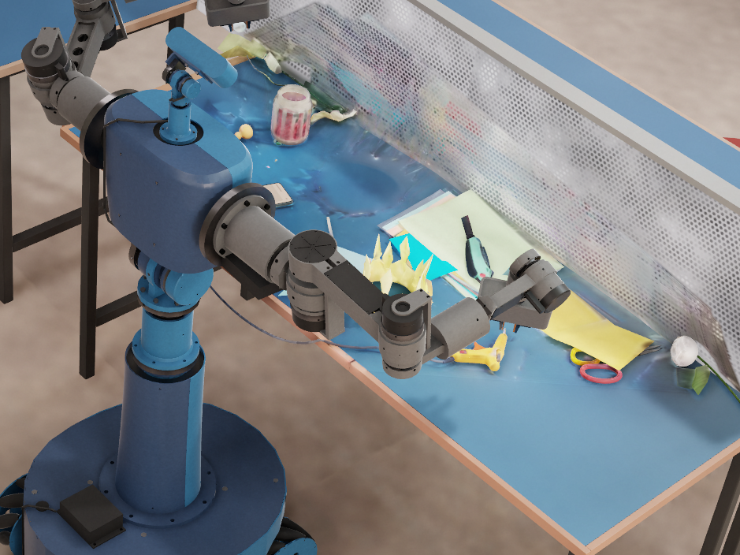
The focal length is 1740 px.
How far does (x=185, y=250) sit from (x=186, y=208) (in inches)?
3.93

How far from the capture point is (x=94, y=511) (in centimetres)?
361.1

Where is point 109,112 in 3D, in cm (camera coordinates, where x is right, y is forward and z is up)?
(-47.7, 318.8, 30.3)

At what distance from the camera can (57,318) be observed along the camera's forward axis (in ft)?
14.91

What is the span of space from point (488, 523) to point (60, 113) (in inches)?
58.70

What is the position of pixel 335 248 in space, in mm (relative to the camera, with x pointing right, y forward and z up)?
(-59, 2957, 49)

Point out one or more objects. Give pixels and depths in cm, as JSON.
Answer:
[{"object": "white ball", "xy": [682, 346], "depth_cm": 349.6}, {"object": "jar", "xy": [291, 117], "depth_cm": 391.2}, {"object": "yellow hot glue gun", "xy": [477, 355], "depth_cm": 344.2}, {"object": "yellow paper sheet", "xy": [593, 333], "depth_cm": 354.9}, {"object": "yellow paper crown", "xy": [395, 273], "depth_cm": 360.7}]

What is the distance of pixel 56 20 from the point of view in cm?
426.3

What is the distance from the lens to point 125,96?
3225 mm

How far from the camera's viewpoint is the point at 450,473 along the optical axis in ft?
14.02

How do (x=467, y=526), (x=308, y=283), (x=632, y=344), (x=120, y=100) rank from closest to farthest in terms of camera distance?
(x=308, y=283), (x=120, y=100), (x=632, y=344), (x=467, y=526)

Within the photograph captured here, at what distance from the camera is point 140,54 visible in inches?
219.53

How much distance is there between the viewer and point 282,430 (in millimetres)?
4319

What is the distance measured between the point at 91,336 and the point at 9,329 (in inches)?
12.16

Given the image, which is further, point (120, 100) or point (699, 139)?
point (699, 139)

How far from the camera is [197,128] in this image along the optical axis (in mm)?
3185

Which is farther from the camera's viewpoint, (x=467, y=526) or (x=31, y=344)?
(x=31, y=344)

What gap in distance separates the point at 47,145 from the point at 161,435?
1828 millimetres
